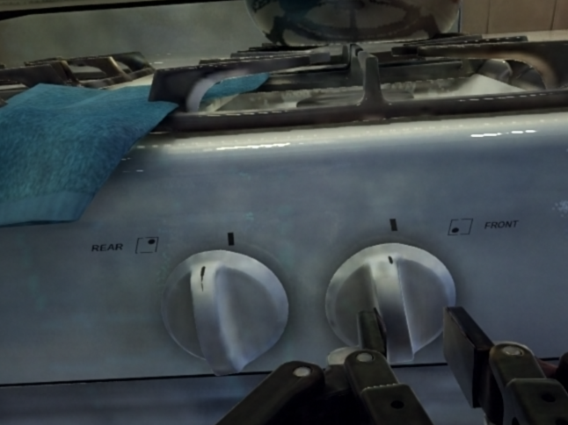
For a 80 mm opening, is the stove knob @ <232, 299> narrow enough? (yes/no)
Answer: Yes
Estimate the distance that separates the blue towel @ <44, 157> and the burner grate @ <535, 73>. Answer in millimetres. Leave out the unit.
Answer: 298
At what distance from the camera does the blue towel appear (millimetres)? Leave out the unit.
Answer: 164
